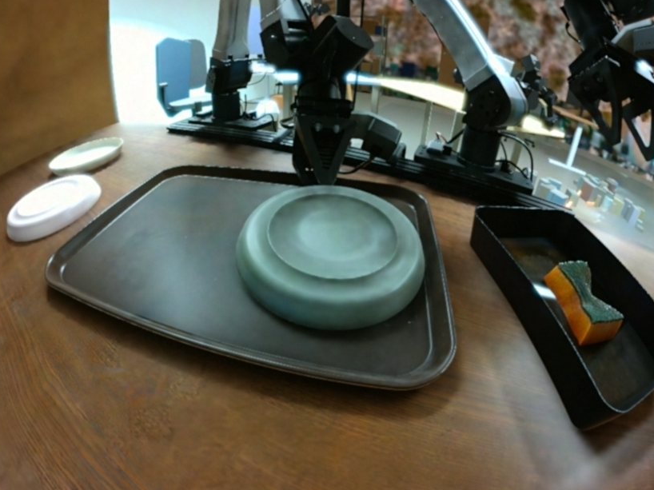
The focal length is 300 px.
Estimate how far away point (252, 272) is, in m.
0.241
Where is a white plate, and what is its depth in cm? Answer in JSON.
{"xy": [42, 210], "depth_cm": 32.3}
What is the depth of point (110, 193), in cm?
41.4
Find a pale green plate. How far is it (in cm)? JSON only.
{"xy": [364, 272], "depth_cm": 24.0}
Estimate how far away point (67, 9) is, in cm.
52.1
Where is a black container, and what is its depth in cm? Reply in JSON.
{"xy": [536, 234], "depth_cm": 32.8}
